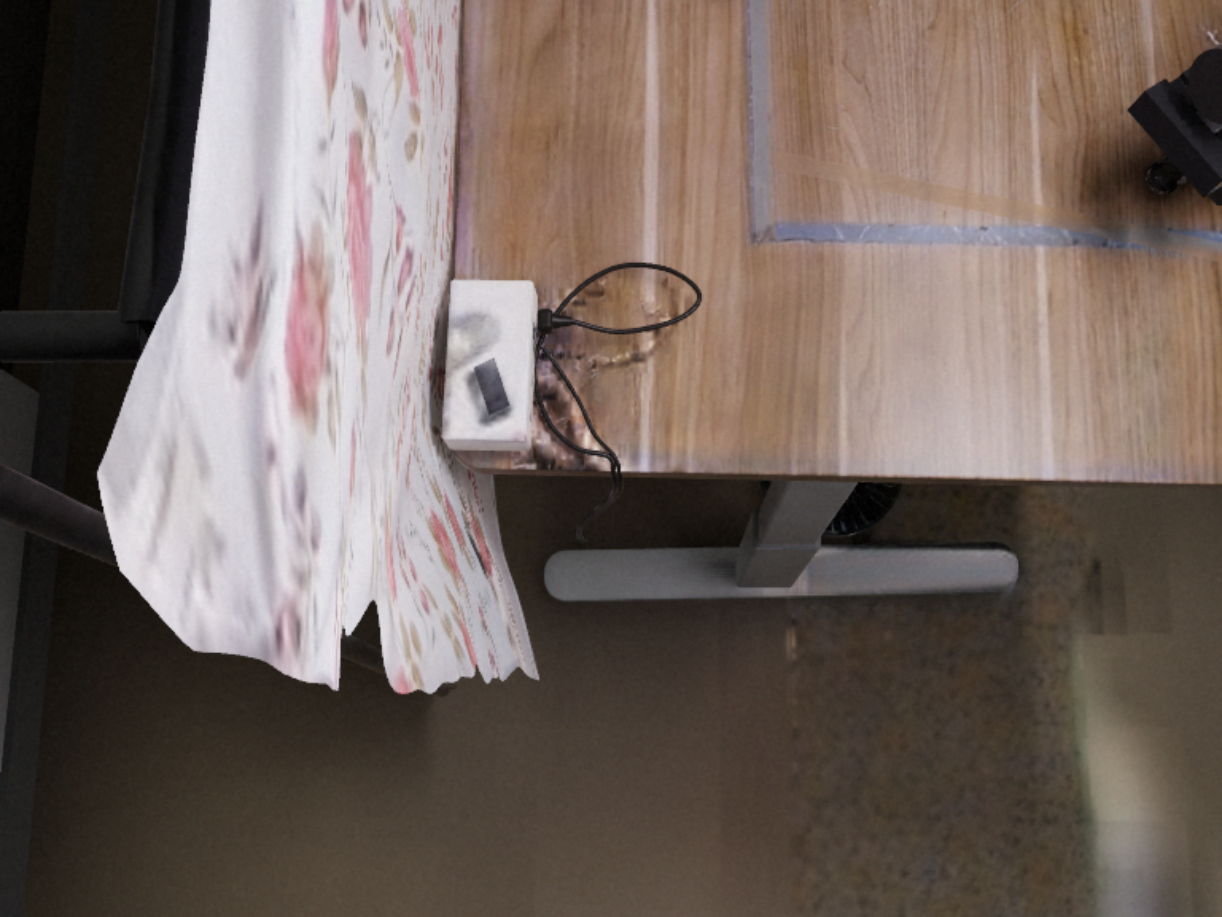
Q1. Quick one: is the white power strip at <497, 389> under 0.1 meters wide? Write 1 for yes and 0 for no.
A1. 1

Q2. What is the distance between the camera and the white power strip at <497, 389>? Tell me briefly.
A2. Estimated at 1.2 meters.

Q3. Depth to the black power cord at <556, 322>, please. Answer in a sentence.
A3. It's 1.2 meters away.

